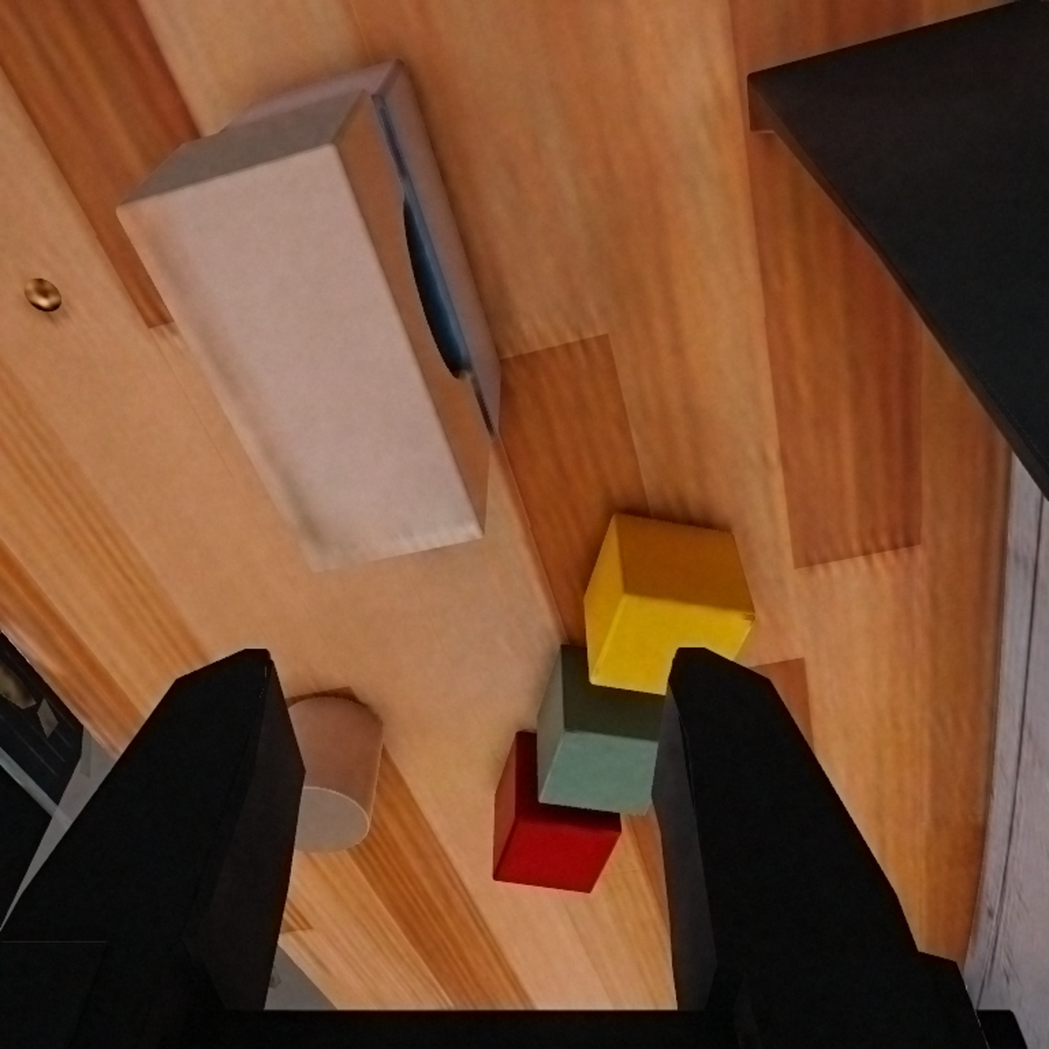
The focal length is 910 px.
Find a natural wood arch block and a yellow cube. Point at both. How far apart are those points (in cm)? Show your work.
Natural wood arch block: at (312, 340), depth ≈ 12.1 cm
Yellow cube: at (653, 604), depth ≈ 18.9 cm
Difference across the image ≈ 6.9 cm
Depth difference = 18.9 − 12.1 = 6.8 cm
Straight-line distance = √(difference across the image² + depth difference²) = √(6.9² + 6.8²) = 9.7 cm
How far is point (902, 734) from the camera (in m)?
0.260
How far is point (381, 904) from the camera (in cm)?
31.7
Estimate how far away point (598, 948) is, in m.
0.336
